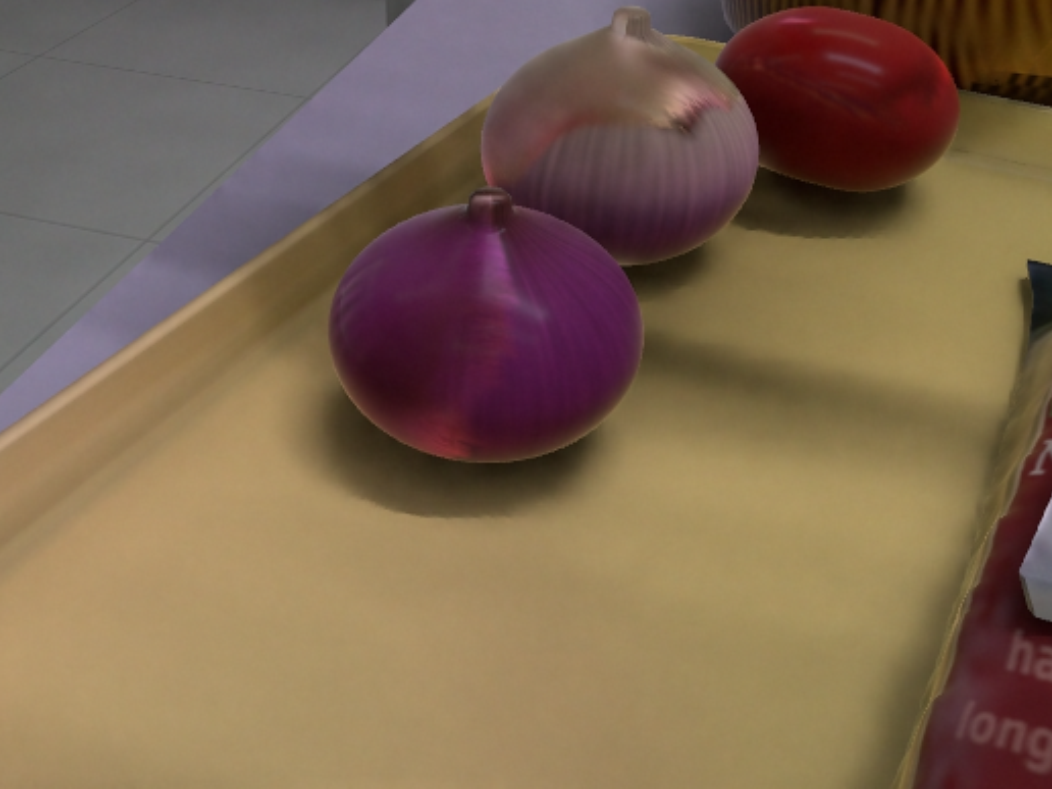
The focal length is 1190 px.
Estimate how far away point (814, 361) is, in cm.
30.2
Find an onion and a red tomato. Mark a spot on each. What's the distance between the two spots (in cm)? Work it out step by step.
Onion: pixel (684, 168), depth ≈ 29.9 cm
Red tomato: pixel (863, 96), depth ≈ 33.0 cm
Gap in the image plane ≈ 6.1 cm
Depth gap = 33.0 - 29.9 = 3.1 cm
Total distance = √(gap in the image plane² + depth gap²) = √(6.1² + 3.1²) = 6.8 cm
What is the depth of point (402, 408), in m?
0.24
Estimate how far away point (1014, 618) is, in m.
0.20
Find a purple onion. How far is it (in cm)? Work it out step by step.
Location: (535, 353)
Edges: (385, 232), (586, 434)
Apparent span = √((586 - 385)² + (434 - 232)²) = 285 px
Actual span ≈ 6.1 cm
Distance from the camera = focal length × actual span / apparent span = 1190 × 6.1 / 285 = 25.5 cm
